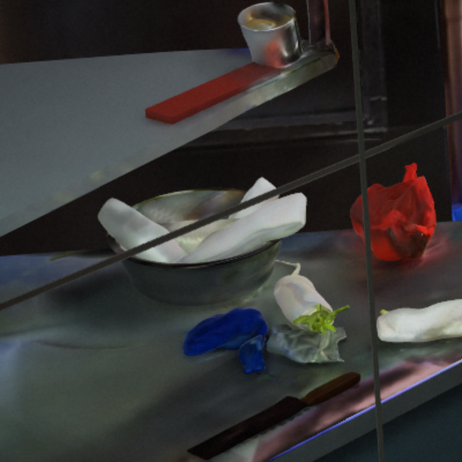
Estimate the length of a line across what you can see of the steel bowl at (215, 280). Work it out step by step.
Actual size ≈ 24.1 cm
Edge pixels: (132, 285), (273, 268)
Size in the image = √((273 - 132)² + (285 - 268)²) = 142 px
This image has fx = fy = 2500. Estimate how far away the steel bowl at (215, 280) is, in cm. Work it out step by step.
Depth = focal length × actual size / size in the image = 2500 × 24.1 / 142 = 424.3 cm
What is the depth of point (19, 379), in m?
4.043
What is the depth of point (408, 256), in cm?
434.0
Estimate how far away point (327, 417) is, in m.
3.869
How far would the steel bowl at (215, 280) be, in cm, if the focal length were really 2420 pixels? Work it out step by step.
Depth = focal length × actual size / size in the image = 2420 × 24.1 / 142 = 410.7 cm
